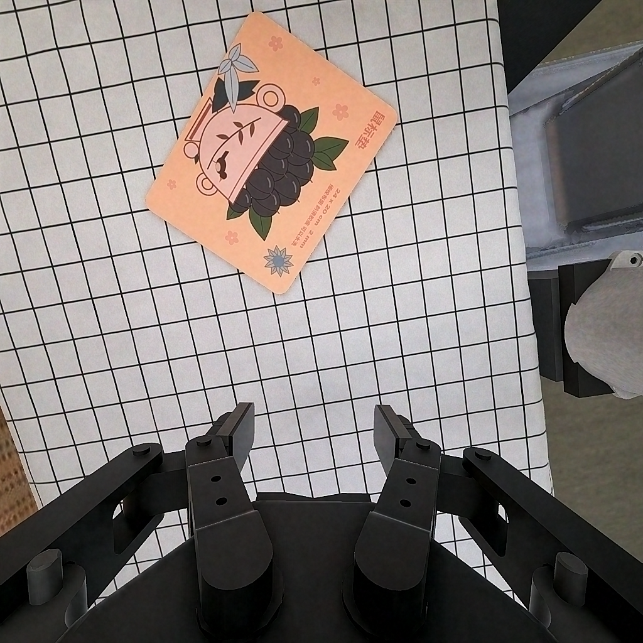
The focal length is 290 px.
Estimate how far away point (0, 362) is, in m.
0.38
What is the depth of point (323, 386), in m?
0.39
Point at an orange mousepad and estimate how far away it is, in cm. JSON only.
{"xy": [252, 198], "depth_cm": 35.6}
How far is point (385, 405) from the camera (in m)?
0.14
